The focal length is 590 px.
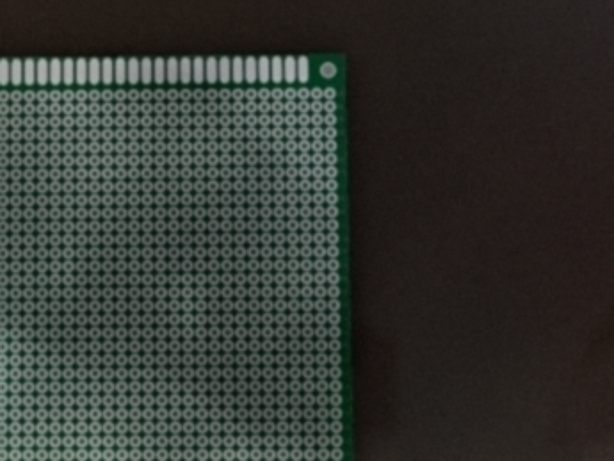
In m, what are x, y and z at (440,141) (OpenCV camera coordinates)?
(0.025, -0.018, 0.126)

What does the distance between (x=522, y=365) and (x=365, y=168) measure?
48mm

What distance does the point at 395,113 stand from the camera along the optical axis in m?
0.12

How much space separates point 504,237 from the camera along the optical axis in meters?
0.13

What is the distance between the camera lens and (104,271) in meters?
0.11

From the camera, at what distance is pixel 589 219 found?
134 mm

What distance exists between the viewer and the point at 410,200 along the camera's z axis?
0.12m

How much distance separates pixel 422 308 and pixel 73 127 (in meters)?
0.08

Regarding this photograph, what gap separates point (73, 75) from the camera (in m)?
0.11

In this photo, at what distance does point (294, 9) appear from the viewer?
4.59 inches

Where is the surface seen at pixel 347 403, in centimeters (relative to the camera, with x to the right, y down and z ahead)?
(0.6, 3.2, 12.4)

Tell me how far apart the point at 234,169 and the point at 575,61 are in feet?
0.23

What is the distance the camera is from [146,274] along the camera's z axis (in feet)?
0.37

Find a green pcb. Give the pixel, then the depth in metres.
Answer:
[171,308], 0.114 metres

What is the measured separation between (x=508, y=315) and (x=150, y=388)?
7.1cm
